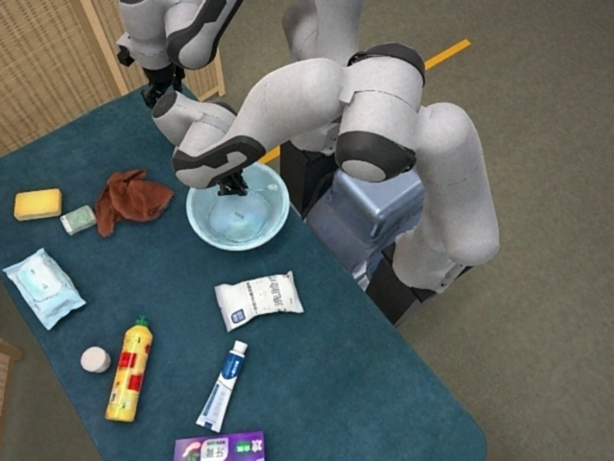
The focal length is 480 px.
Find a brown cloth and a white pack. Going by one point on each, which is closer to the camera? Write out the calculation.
Brown cloth: at (120, 194), depth ~ 128.4 cm
White pack: at (235, 314), depth ~ 116.1 cm
Depths: 116.1 < 128.4
Closer to the camera: white pack
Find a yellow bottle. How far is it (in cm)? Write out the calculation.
Position in the image: (124, 409)
Opposite edges: (119, 420), (140, 325)
Size in pixels = sqrt((140 - 119)**2 + (420 - 325)**2) = 97 px
Real size ~ 20.5 cm
Distance = focal length * real size / size in pixels = 480 * 20.5 / 97 = 101.4 cm
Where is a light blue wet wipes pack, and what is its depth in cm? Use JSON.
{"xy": [53, 284], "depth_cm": 113.0}
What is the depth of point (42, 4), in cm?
149.1
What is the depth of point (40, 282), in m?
1.131
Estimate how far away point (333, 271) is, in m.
1.251
